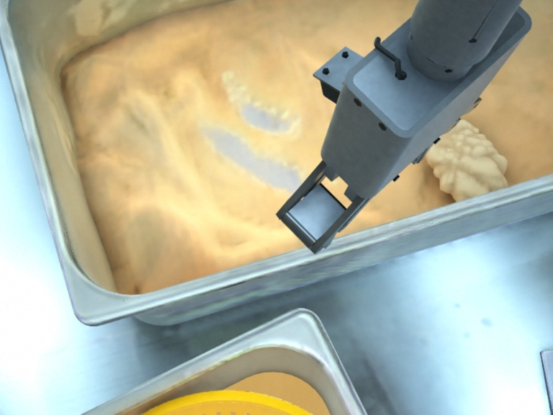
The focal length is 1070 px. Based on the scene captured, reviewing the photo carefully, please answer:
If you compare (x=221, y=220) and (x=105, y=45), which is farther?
(x=105, y=45)

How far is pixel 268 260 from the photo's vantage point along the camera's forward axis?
764mm

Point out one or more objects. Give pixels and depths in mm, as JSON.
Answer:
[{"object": "large steel pan", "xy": [32, 63], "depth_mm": 884}]

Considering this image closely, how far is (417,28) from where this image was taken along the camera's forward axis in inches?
19.16

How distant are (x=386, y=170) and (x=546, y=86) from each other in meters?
0.44

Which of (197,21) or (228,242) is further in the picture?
(197,21)

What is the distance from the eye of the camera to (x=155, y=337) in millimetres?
898

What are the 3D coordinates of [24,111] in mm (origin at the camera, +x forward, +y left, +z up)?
(814, 192, 73)

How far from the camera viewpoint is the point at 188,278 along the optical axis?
0.87 m

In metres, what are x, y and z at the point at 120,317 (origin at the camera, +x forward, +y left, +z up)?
(0.753, 0.110, -0.078)

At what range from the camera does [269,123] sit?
96.4cm

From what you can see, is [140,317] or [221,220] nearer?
[140,317]

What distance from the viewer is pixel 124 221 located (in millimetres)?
891

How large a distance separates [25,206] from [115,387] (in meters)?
0.18

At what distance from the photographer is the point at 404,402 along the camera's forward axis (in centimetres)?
87.2

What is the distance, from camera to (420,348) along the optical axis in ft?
2.91

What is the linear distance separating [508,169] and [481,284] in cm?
10.0

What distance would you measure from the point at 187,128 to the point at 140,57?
79 millimetres
